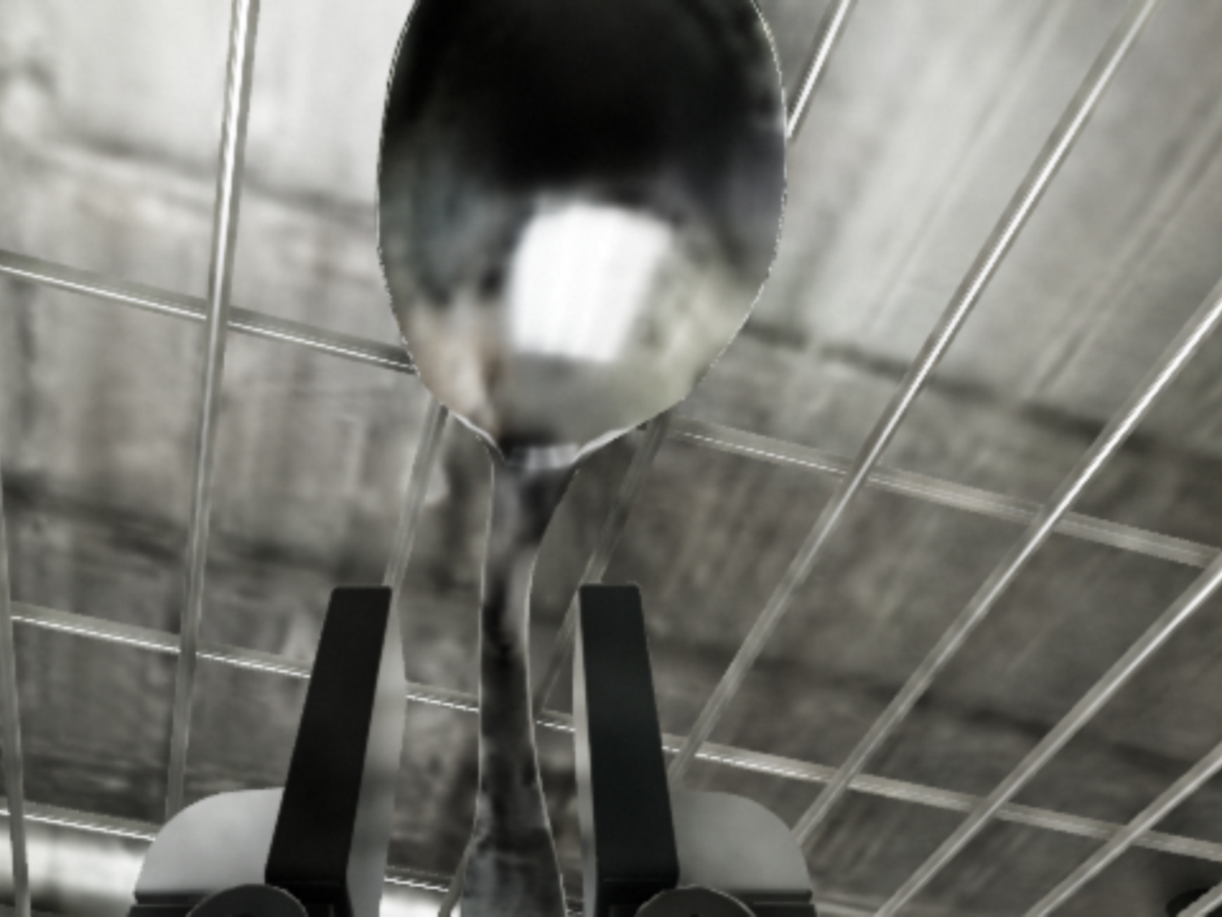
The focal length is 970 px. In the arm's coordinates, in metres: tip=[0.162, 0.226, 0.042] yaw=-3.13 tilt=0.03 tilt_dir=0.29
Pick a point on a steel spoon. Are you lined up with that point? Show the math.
Steel spoon: pixel (617, 164)
Going straight down, the gripper lands at: (490, 614)
Gap right in the picture ≈ 0.013 m
Gap up in the picture ≈ 0.056 m
Picture right, in the arm's axes = (cos(yaw), sin(yaw)) = (cos(-3.13), sin(-3.13)) = (-1.000, -0.012)
Picture up, in the arm's axes = (-sin(yaw), cos(yaw)) = (0.012, -1.000)
Move = gap right × picture right + gap up × picture up = 0.013 × (-1.000, -0.012) + 0.056 × (0.012, -1.000) = (-0.012, -0.056) m
Target = tip + move = (0.162, 0.226) + (-0.012, -0.056) = (0.150, 0.170) m
Distance to move = √((-0.012)² + (-0.056)²) = 0.057 m
Lined up (within 0.02 m)? 0.057 ≥ 0.02, so no
